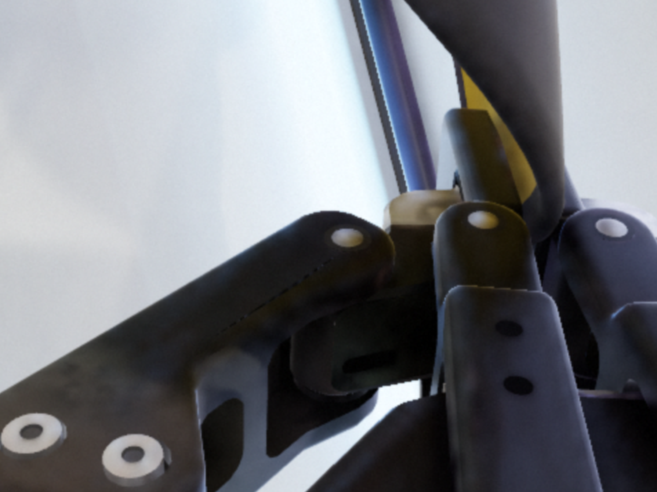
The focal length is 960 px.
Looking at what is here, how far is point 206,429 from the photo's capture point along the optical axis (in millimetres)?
115

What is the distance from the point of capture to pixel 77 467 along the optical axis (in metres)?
0.085

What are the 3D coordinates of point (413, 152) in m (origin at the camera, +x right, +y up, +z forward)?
(0.042, 0.047, 0.480)

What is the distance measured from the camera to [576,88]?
0.452 meters

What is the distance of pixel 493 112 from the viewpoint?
0.551 ft

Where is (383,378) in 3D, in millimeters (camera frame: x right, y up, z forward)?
(7, -17, 127)

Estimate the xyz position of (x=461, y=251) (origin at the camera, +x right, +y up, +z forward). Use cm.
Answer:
(1.6, -0.1, 11.9)

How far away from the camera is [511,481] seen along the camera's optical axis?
0.263ft

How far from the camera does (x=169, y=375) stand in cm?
9.6

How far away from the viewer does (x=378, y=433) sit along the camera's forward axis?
94mm

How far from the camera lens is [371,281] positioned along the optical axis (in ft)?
0.383

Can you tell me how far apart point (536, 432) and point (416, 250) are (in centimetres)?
4.7

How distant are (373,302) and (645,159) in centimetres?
35.6

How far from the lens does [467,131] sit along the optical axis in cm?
15.4
